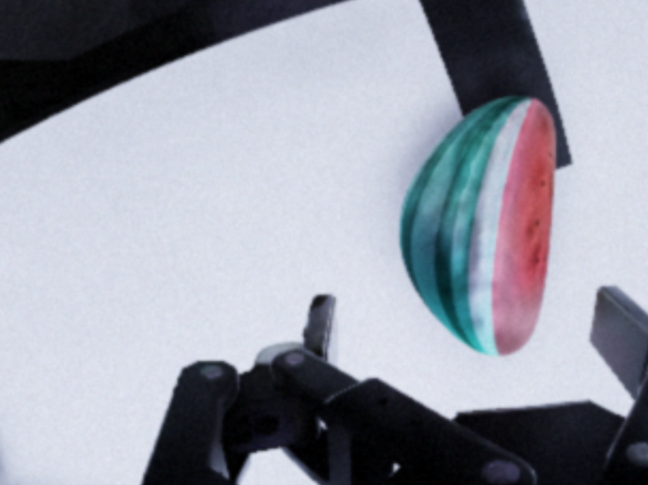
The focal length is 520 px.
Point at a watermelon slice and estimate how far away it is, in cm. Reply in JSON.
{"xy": [467, 184], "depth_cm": 20.4}
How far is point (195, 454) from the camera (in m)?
0.08
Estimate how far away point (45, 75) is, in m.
0.76
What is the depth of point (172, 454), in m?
0.08
